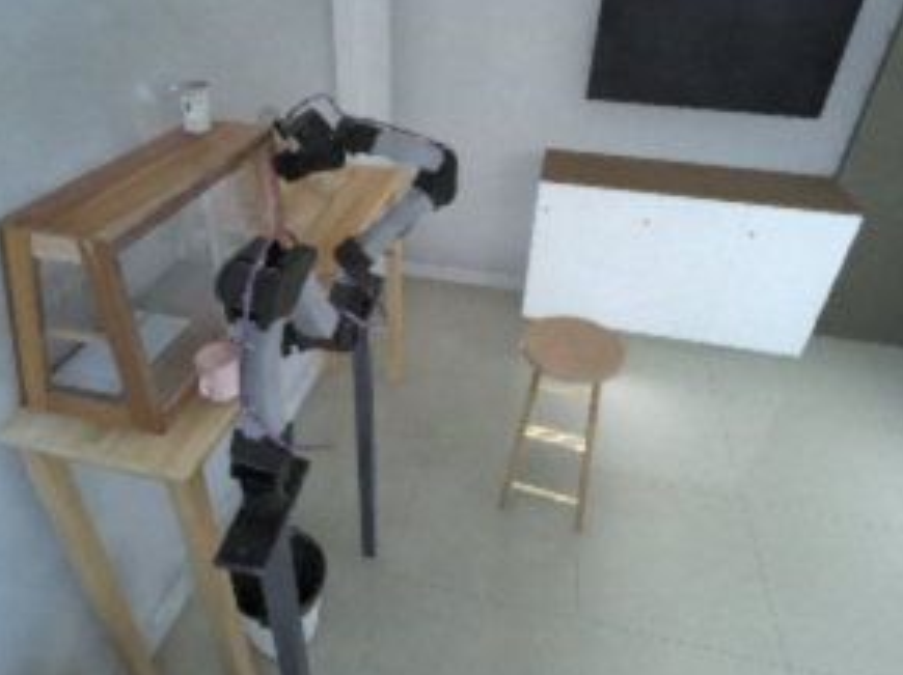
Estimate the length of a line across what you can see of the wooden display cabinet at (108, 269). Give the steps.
Physical size ≈ 55.5 cm
Opposite edges: (62, 413), (150, 140)
Size in pixels = √((150 - 62)² + (413 - 140)²) = 287 px
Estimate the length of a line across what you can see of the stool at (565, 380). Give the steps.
Physical size ≈ 64.5 cm
Opposite edges: (535, 494), (582, 317)
Size in pixels = √((582 - 535)² + (494 - 317)²) = 183 px
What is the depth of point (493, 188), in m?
3.168
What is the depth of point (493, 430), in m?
2.514
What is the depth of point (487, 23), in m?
2.759
